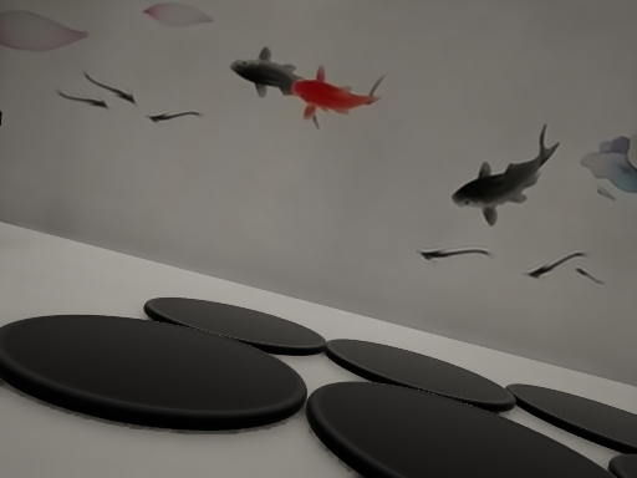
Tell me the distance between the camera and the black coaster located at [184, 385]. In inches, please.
5.8
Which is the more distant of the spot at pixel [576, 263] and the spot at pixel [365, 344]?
spot at pixel [576, 263]
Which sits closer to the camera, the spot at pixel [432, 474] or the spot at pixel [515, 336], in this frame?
spot at pixel [432, 474]
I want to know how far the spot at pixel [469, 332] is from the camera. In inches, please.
21.2
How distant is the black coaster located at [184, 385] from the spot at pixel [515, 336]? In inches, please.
18.7
